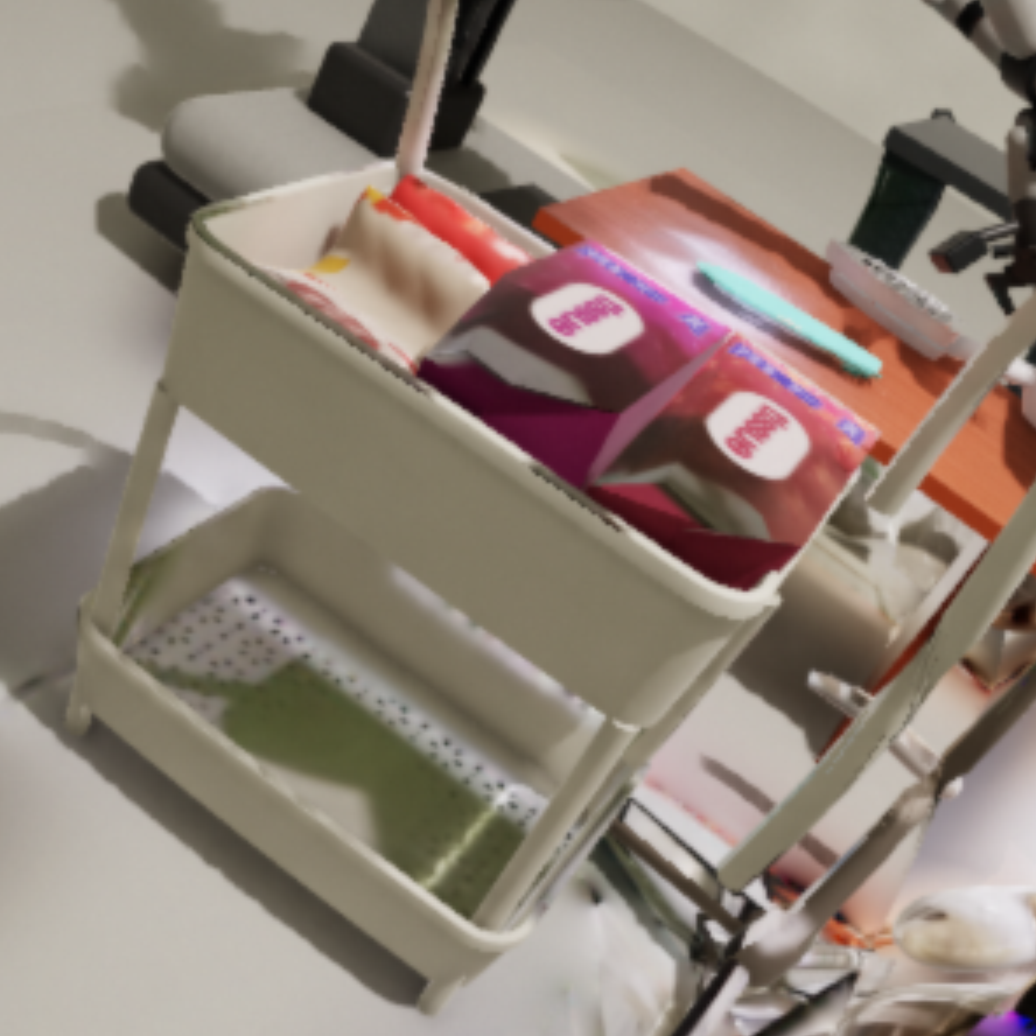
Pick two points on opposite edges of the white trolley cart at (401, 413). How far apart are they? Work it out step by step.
True size ≈ 35.9 cm
Edge pixels: (189, 253), (731, 663)
Size in pixels = sqrt((731 - 189)^2 + (663 - 253)^2) = 680 px
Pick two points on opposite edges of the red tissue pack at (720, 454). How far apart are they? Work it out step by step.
True size ≈ 10.7 cm
Edge pixels: (658, 409), (818, 524)
Size in pixels = sqrt((818 - 658)^2 + (524 - 409)^2) = 197 px
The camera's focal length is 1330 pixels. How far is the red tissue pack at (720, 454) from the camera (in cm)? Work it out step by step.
Distance from the camera = focal length * true size / size in pixels = 1330 * 10.7 / 197 = 72.2 cm
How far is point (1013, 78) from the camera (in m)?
1.063
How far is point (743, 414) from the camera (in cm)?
72.1
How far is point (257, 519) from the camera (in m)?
1.024
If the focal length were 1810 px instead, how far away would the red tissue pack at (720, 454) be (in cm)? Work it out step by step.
Distance from the camera = focal length * true size / size in pixels = 1810 * 10.7 / 197 = 98.3 cm
